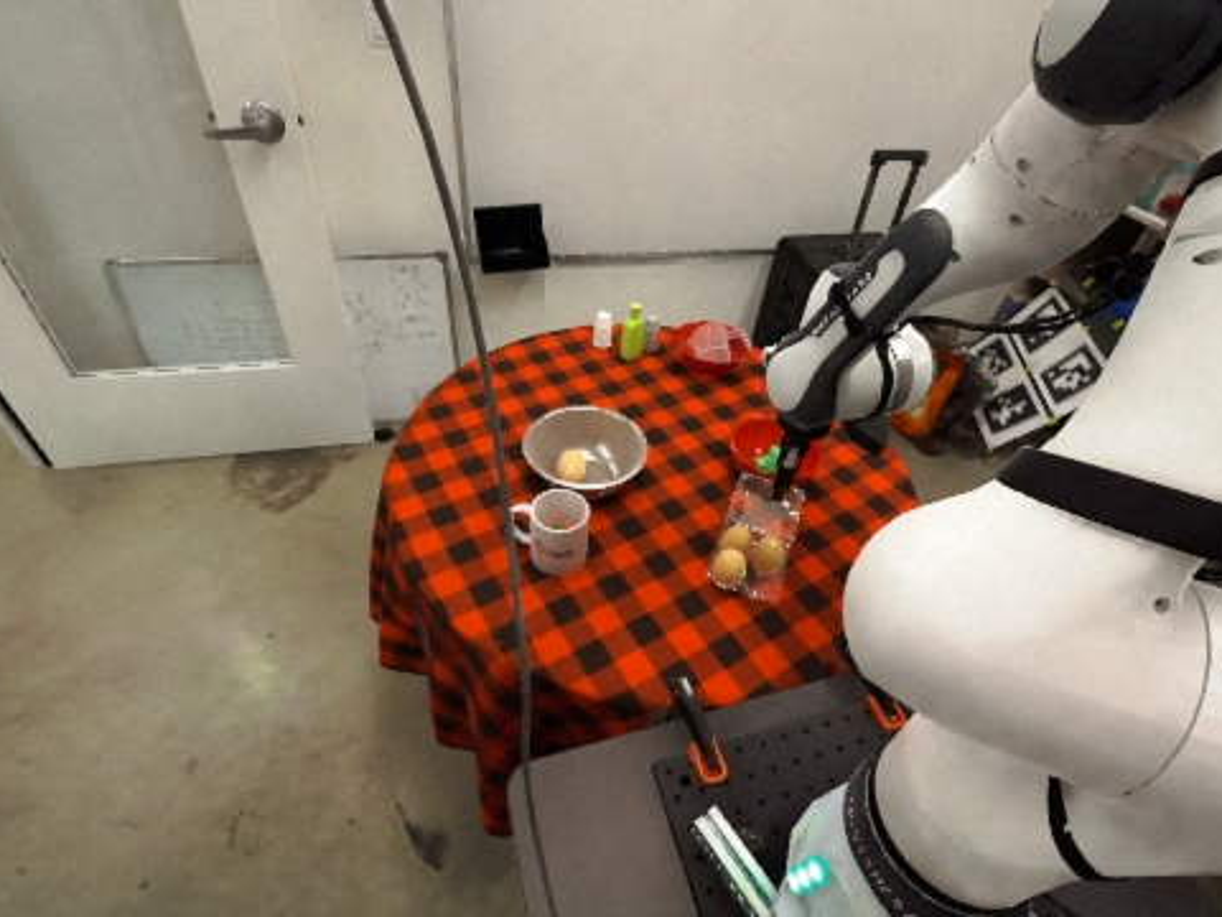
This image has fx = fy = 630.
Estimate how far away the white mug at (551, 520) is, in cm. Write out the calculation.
Actual size ≈ 12.2 cm
Edges: (551, 489), (551, 575)
Apparent size = 575 - 489 = 86 px
Depth = focal length × actual size / apparent size = 630 × 12.2 / 86 = 89.4 cm
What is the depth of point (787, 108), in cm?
191.0
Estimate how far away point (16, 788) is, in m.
1.292
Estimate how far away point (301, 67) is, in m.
1.549
